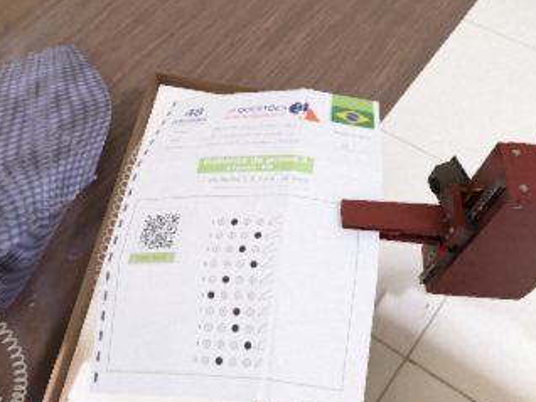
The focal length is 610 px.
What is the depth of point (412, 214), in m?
0.441
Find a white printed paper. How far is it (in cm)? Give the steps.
Location: (199, 295)
Edge pixels: (106, 232), (377, 257)
Size in pixels = sqrt((377 - 106)^2 + (257 - 232)^2) = 272 px
True size ≈ 20.6 cm
Depth = focal length * true size / size in pixels = 610 * 20.6 / 272 = 46.2 cm
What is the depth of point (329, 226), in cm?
43.7
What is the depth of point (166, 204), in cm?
46.8
